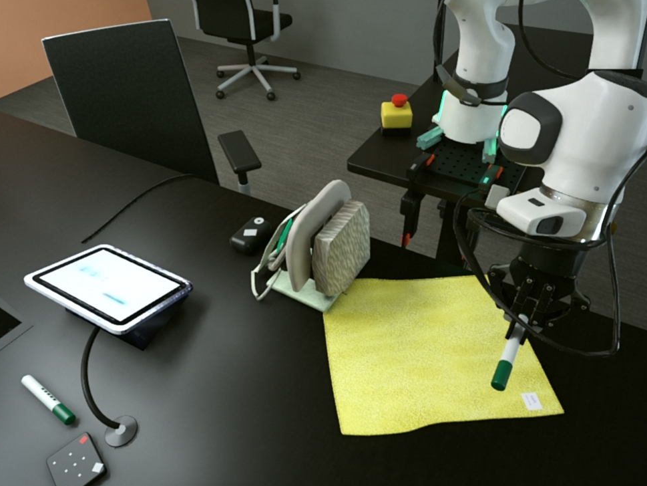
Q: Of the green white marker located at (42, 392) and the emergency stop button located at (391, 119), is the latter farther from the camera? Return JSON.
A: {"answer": true}
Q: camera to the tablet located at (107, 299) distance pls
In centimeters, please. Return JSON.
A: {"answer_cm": 82.0}
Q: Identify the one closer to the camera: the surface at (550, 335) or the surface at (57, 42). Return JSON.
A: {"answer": "surface at (550, 335)"}
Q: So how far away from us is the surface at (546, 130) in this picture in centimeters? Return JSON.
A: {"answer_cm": 51.8}
